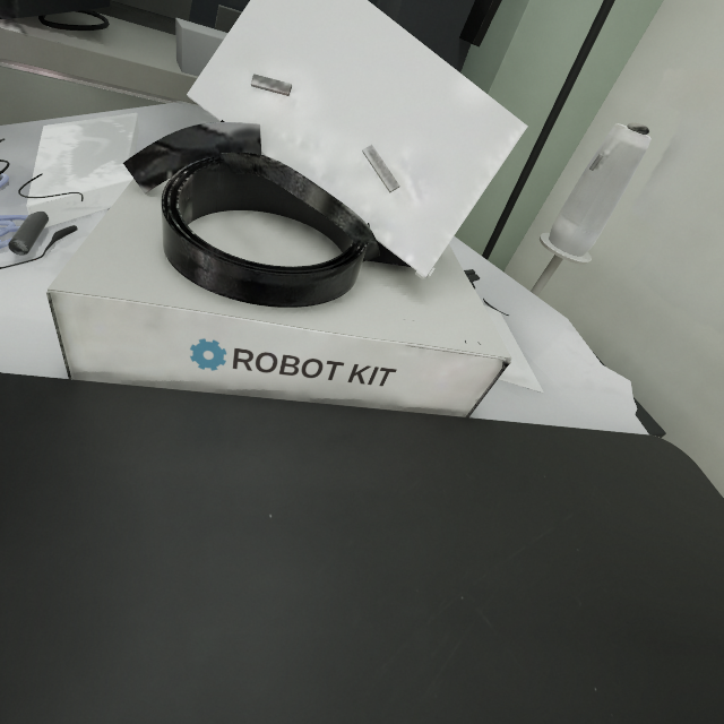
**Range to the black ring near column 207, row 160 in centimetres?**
about 44.3 cm

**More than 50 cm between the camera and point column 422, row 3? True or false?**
true

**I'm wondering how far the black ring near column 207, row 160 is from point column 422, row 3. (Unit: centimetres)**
about 99.0 cm

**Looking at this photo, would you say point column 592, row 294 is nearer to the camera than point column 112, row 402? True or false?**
false

